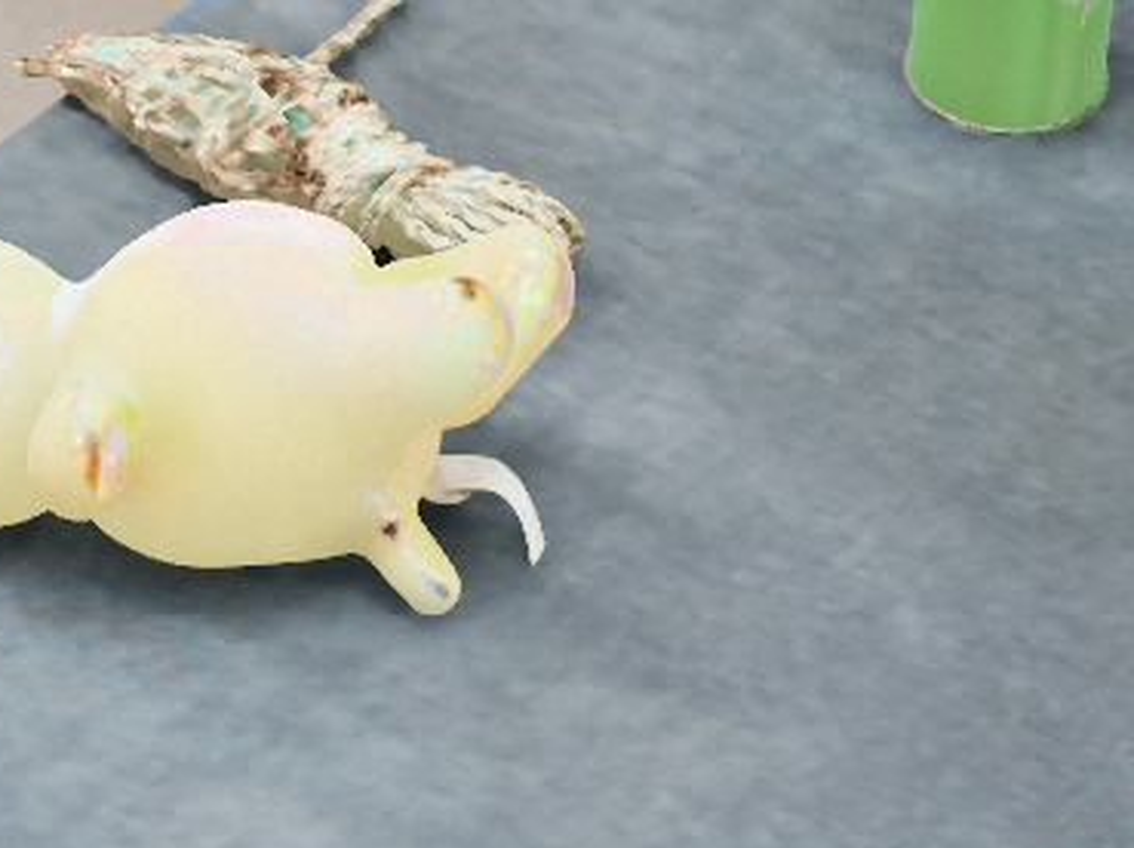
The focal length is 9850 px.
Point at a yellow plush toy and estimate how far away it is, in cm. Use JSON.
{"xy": [339, 367], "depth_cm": 297.4}
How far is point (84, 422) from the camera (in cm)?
298.2
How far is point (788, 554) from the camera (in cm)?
305.3
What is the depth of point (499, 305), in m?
2.98
